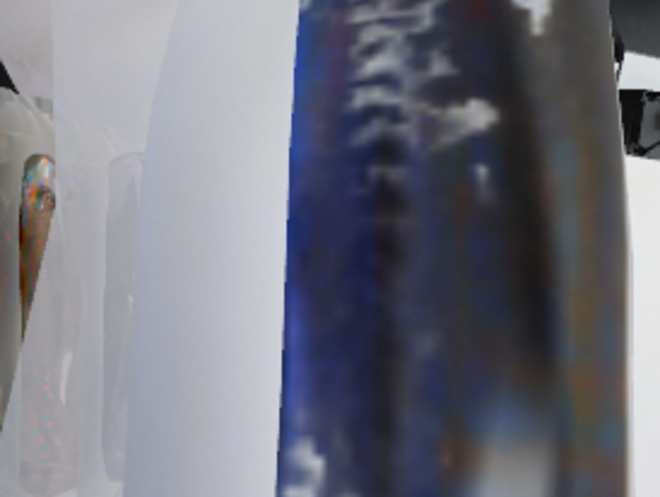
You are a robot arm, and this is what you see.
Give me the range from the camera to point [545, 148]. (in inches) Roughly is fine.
The camera is 3 in from point [545, 148].

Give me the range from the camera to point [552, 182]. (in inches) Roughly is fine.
The camera is 3 in from point [552, 182].

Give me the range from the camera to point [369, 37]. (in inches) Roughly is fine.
The camera is 3 in from point [369, 37].

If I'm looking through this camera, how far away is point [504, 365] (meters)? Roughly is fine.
Its depth is about 0.06 m.

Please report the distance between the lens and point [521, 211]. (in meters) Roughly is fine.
Approximately 0.07 m.

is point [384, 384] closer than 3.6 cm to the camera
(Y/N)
N

